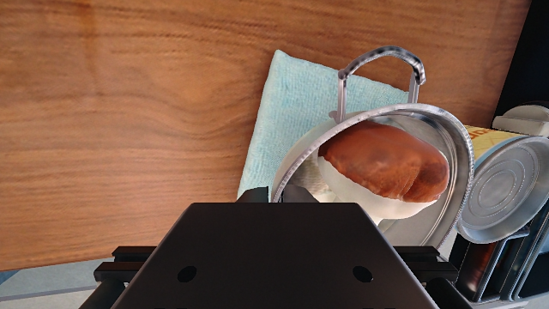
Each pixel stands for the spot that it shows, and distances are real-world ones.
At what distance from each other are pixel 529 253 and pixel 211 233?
25.8 centimetres

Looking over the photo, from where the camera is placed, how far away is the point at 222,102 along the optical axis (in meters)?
0.122

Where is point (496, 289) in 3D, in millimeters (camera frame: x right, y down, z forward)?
(193, 118, 176)

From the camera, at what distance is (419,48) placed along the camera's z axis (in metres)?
0.135

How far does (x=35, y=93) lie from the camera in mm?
103

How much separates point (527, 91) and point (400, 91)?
0.318 ft

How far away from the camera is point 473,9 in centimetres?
13.4

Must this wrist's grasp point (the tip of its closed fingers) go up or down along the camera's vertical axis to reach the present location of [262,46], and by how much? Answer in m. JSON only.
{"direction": "up", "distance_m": 0.086}

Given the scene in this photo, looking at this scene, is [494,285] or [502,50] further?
[494,285]

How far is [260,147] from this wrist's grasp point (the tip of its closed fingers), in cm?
3.8

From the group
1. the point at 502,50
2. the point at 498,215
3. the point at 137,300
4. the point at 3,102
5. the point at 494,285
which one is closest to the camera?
the point at 137,300

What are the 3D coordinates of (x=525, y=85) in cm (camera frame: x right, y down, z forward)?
(18.0, -4.9, 14.4)

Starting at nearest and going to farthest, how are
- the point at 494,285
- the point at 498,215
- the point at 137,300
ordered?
the point at 137,300 < the point at 498,215 < the point at 494,285

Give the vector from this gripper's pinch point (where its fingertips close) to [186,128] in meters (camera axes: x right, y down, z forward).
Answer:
(-0.053, -0.040, 0.020)

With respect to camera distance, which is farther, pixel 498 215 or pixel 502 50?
pixel 502 50

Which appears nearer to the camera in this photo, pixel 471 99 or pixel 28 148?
pixel 28 148

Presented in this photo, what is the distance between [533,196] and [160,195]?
0.233 metres

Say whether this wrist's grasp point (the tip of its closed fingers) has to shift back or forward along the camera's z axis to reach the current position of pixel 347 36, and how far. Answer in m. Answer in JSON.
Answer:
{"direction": "forward", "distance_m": 0.022}

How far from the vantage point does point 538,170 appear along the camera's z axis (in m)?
0.119

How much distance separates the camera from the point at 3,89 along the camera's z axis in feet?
0.327

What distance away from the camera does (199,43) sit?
11.0 centimetres

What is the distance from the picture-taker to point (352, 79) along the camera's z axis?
125mm

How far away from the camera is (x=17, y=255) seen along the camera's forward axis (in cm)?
12.6

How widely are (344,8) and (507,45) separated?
0.132 metres

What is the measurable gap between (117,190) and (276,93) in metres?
0.116

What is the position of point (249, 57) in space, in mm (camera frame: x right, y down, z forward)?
(-15, -56, 117)

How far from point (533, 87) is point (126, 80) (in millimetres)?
262
